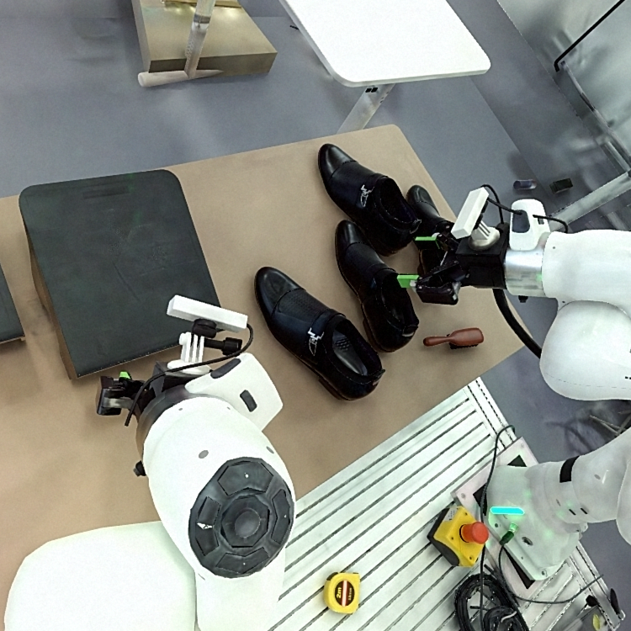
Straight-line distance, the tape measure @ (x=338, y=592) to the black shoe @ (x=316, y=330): 0.437 metres.
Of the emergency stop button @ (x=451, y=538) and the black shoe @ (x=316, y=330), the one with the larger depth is the emergency stop button.
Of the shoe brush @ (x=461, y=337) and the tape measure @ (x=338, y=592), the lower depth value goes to the tape measure.
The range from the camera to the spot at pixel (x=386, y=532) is 0.940 metres.
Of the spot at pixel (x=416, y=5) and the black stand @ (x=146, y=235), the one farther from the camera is the spot at pixel (x=416, y=5).
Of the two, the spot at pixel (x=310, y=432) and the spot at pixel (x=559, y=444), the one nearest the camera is the spot at pixel (x=310, y=432).
